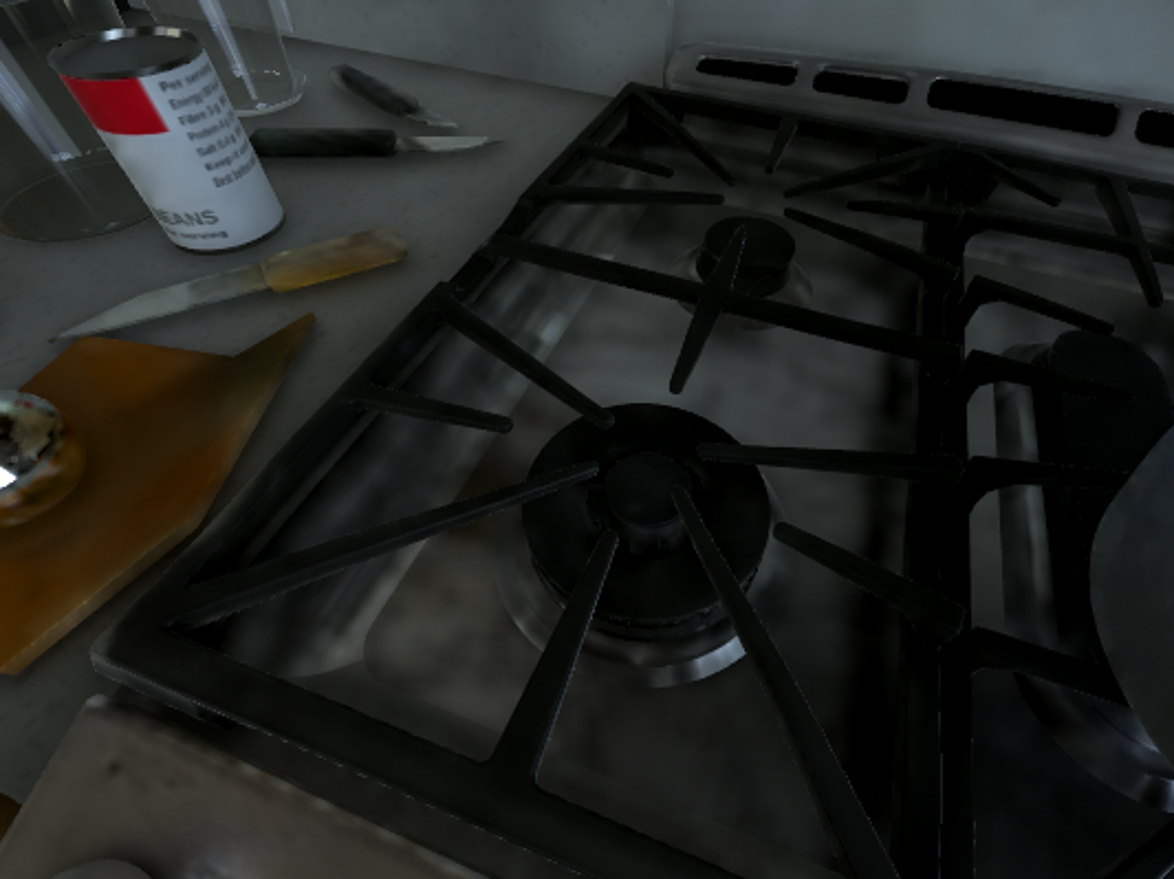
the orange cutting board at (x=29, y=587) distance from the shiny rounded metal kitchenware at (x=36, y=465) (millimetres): 50
